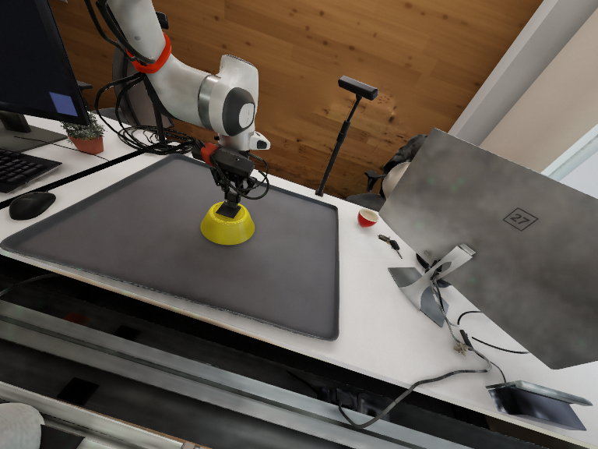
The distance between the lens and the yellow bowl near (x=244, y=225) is 24.8 inches.
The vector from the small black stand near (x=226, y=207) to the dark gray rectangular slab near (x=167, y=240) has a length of 7.6 inches.
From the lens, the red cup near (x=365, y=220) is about 33.7 inches away.
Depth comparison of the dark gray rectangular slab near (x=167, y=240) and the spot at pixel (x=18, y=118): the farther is the spot at pixel (x=18, y=118).
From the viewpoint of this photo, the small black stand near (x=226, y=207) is 25.0 inches away.
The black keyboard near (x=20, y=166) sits 22.8 inches from the camera.
